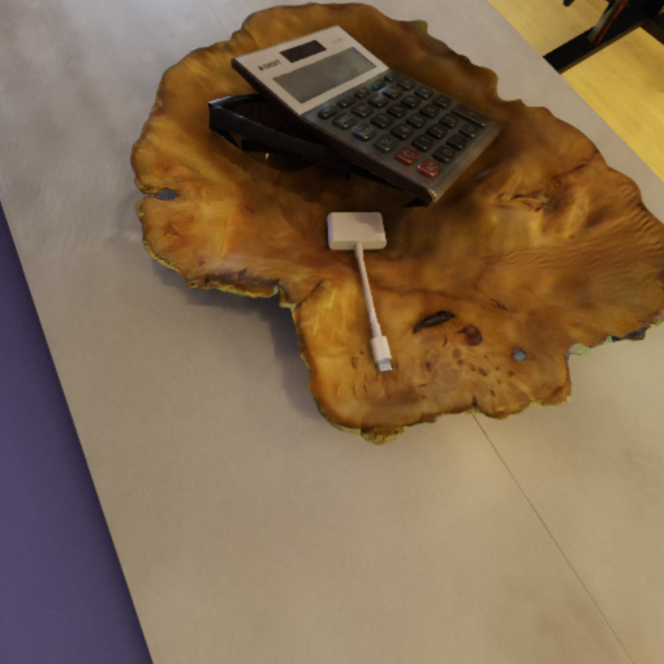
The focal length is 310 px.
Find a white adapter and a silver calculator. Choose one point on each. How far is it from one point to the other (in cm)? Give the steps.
White adapter: pixel (367, 228), depth: about 20.5 cm
Silver calculator: pixel (386, 129), depth: about 17.6 cm
Gap in the image plane: about 4.8 cm
Depth gap = 20.5 - 17.6 = 2.9 cm
Total distance = sqrt(gap in the image plane^2 + depth gap^2) = sqrt(4.8^2 + 2.9^2) = 5.6 cm
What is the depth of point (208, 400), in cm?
19.9
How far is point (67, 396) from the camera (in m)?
0.20
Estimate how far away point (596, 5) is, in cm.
130.7
